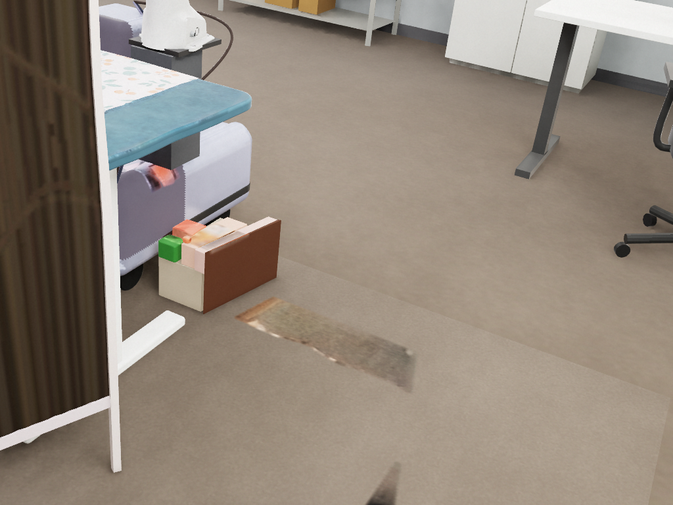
What depth does the camera see the carton @ [208, 284] at?
A) 4.53 metres
B) 2.30 metres
C) 8.93 metres
B

Tell me the distance between the box @ [206, 235] and the green block @ [167, 251].
A) 0.06 metres
B) 0.12 metres
B

Along the viewing direction, how far away is the green block @ [167, 251]?
A) 0.96 metres
B) 2.30 metres
C) 1.49 metres
D) 0.62 metres
B

How far does the camera sit from the box @ [206, 235]?
A) 3.90 metres
B) 2.34 metres
C) 1.40 metres
B

From where this photo was taken, how far away is the spot at [91, 108]?
A) 0.86 metres
B) 1.35 metres
B

Looking at this photo, what's the depth of the spot at [47, 397]?
A) 1.56 metres
B) 0.74 metres
A

Depth of the spot at [146, 0] from the viewer?
A) 2.10 metres
B) 4.48 metres
A

Less than 0.7 metres from the camera: is that where the spot at [89, 305] is?
A) No
B) Yes
A

